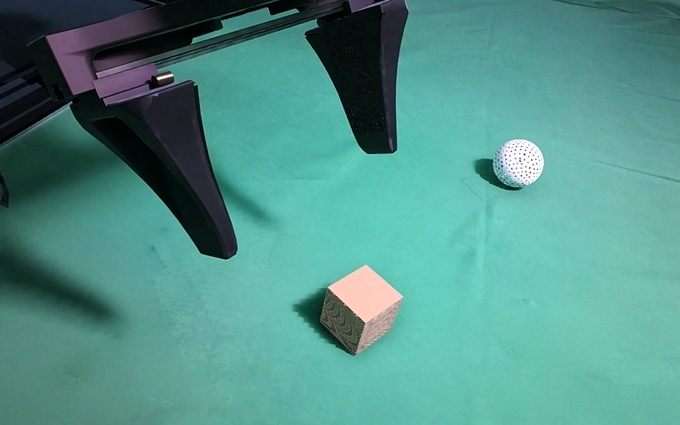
How far off is the white perforated ball at pixel x=527, y=180 from whoever took this picture? (Unit: meters)
Its depth is about 0.422 m.

How far off is the surface at x=20, y=36 from whoever took this picture? (Unit: meters)
Its depth is about 0.601 m.

How far off is the surface at x=329, y=350 from whoever took this picture? (Unit: meters)
Its depth is about 0.284 m.

How far off is the surface at x=45, y=136 from whoever took this picture? (Unit: meters)
Its depth is about 0.386 m.

How far off is the surface at x=310, y=202 from whoever took this picture? (Unit: meters)
Its depth is about 0.380 m.

How far off is the surface at x=356, y=37 from whoever took this picture? (Unit: meters)
Its depth is about 0.244 m.

Along the camera's viewing axis, how much farther is the surface at x=617, y=61 than the surface at x=661, y=191? (Unit: meters)
0.269 m behind.

Tell me the distance between the white perforated ball at pixel x=527, y=180 and the surface at x=20, y=36. (Unit: meters)
0.584 m or so.

